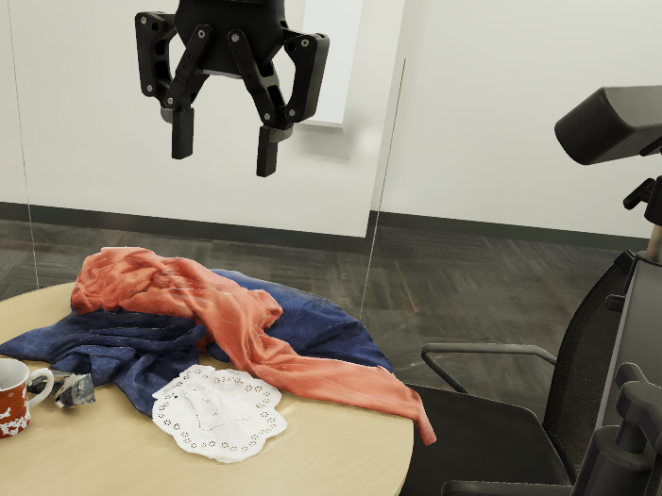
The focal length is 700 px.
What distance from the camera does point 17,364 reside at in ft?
3.61

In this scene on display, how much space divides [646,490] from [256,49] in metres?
0.36

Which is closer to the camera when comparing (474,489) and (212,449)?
(212,449)

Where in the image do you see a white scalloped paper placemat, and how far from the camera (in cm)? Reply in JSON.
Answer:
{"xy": [183, 412], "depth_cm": 116.0}

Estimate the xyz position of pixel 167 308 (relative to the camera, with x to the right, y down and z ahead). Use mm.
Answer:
(-322, 120, 1359)

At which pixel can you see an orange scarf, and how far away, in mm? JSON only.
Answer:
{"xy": [306, 377], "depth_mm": 1281}

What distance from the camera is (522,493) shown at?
50.53 inches

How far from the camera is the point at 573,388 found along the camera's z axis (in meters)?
1.63

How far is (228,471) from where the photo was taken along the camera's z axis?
107.0 cm

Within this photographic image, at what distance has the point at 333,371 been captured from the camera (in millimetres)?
1316

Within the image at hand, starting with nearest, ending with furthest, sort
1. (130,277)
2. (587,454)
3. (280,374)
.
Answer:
(587,454), (280,374), (130,277)

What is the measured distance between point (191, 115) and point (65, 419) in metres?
0.78

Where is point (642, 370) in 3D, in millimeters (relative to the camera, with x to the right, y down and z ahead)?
(135, 53, 304)

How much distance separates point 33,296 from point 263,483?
0.73m

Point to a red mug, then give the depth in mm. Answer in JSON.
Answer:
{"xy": [7, 408], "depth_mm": 1048}

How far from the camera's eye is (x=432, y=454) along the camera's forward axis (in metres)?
1.54

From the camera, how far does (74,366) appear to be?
124.5 cm

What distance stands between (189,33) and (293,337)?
965mm

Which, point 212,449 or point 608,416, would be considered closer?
point 608,416

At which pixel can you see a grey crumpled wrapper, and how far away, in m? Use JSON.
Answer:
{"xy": [83, 388], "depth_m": 1.141}

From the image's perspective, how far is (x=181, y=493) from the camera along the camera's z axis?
1.01m
